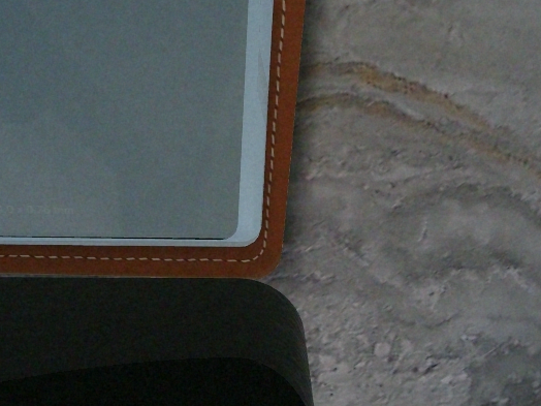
Report the depth difference of the point at (443, 331) with respect to the point at (66, 248).
25 millimetres
What is the distance between the camera and the point at (522, 11)?
145 millimetres
what's the real distance the point at (473, 166) to the point at (414, 19)
34 millimetres
Please tell me the depth of the point at (414, 19) as seen from the camera.
144 millimetres
Does the point at (473, 166) fall at a range of less than 290 millimetres from the camera? Yes or no?
Yes
In this picture, how far from the camera is the point at (524, 385)?
187 millimetres
the point at (324, 364) further than 80 millimetres from cam
Yes or no?
Yes
